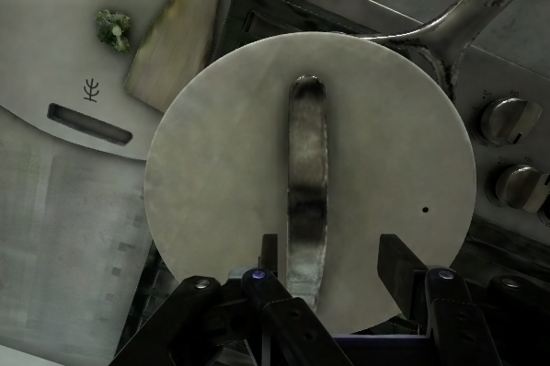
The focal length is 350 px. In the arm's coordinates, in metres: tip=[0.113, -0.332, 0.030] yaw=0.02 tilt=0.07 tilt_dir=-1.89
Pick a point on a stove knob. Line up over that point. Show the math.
Stove knob: pixel (518, 190)
Spot straight below the gripper: (323, 231)
Offset right in the image ≈ 0.206 m
Offset up in the image ≈ -0.035 m, after correcting for the viewing angle (in raw pixels, the point is above the landing spot)
Image right, in the arm's axes = (cos(yaw), sin(yaw)) = (cos(0.02), sin(0.02)) = (1.000, 0.020)
Image up, in the arm's axes = (-sin(yaw), cos(yaw)) = (-0.020, 1.000)
Move = offset right × image right + offset up × image up = 0.206 × (1.000, 0.020) + (-0.035) × (-0.020, 1.000) = (0.207, -0.031) m
Target = tip + move = (0.113, -0.332) + (0.207, -0.031) = (0.320, -0.363) m
Length of the move = √(0.207² + (-0.031)²) = 0.209 m
Lined up before moving (within 0.02 m)? 0.209 ≥ 0.02, so no
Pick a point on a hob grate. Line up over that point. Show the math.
Hob grate: pixel (496, 251)
Spot straight below the gripper: (323, 231)
Offset right in the image ≈ 0.196 m
Offset up in the image ≈ -0.098 m
Image right, in the arm's axes = (cos(yaw), sin(yaw)) = (cos(0.02), sin(0.02)) = (1.000, 0.020)
Image up, in the arm's axes = (-sin(yaw), cos(yaw)) = (-0.020, 1.000)
Move = offset right × image right + offset up × image up = 0.196 × (1.000, 0.020) + (-0.098) × (-0.020, 1.000) = (0.198, -0.094) m
Target = tip + move = (0.113, -0.332) + (0.198, -0.094) = (0.311, -0.426) m
Length of the move = √(0.198² + (-0.094)²) = 0.219 m
Lined up before moving (within 0.02 m)? 0.219 ≥ 0.02, so no
